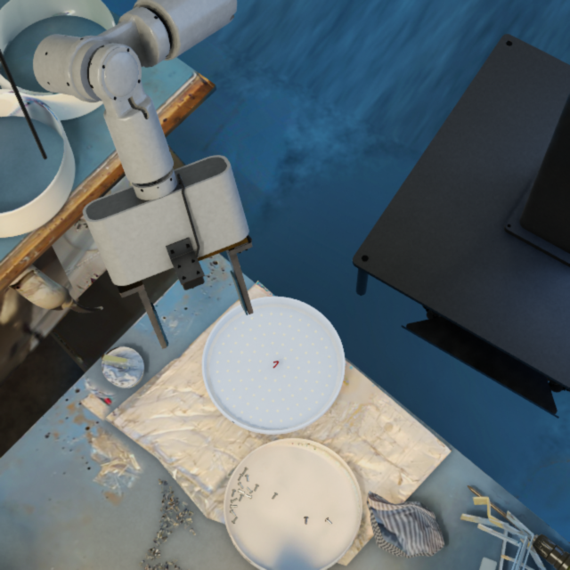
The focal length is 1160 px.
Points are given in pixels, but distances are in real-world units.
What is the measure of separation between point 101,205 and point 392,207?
0.953 m

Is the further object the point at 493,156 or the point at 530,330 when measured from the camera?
the point at 493,156

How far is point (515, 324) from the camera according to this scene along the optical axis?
200.6 centimetres

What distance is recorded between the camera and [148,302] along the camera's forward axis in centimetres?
128.5

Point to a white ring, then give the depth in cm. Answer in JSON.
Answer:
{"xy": [21, 219], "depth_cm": 150.4}

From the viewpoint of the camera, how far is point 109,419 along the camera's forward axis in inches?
56.48

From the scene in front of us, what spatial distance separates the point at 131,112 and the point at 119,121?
15 mm

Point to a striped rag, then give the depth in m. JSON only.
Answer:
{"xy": [408, 524], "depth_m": 1.325}

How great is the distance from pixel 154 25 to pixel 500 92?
1.134m

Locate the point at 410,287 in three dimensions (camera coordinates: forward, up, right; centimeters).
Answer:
(203.6, -0.4, 22.0)

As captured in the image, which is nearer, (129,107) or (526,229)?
(129,107)

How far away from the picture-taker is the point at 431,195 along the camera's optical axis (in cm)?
210.2

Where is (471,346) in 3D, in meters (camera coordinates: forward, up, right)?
(2.154, -0.113, 0.347)

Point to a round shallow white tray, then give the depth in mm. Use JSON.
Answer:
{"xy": [295, 366], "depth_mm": 1438}

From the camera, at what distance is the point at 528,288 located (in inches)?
79.96

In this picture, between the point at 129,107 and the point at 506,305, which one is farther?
the point at 506,305

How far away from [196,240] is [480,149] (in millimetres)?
1028

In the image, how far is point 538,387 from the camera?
212.1cm

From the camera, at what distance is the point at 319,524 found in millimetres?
1373

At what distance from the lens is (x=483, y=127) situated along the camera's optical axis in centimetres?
215.3
